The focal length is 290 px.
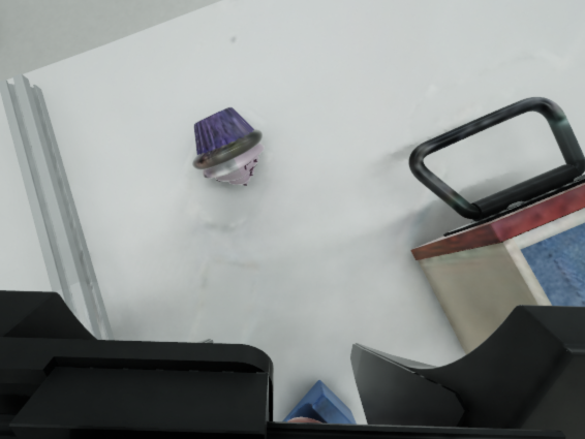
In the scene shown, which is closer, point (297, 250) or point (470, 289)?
point (470, 289)

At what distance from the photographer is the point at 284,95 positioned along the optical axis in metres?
0.248

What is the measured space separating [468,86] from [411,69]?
47 mm

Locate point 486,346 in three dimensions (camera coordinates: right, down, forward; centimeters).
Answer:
(4.0, 2.6, 5.9)

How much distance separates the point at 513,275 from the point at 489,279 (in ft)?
0.056

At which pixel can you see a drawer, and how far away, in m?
(526, 214), 0.133 m

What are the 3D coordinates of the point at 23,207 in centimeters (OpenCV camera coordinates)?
(-21.9, -0.9, 22.8)

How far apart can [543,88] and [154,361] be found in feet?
1.071

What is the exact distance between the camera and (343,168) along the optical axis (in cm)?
23.3

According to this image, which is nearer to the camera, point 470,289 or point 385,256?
point 470,289

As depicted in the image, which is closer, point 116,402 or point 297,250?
point 116,402

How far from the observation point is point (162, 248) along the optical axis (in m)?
0.219

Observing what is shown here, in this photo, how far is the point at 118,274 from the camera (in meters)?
0.215

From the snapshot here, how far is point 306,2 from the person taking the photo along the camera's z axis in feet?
0.881

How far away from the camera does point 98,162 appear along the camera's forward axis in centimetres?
23.6

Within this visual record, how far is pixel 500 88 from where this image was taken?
24.7 cm

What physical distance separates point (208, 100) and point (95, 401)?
0.824 feet

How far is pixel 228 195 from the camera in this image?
229 mm

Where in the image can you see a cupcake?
(236,153)
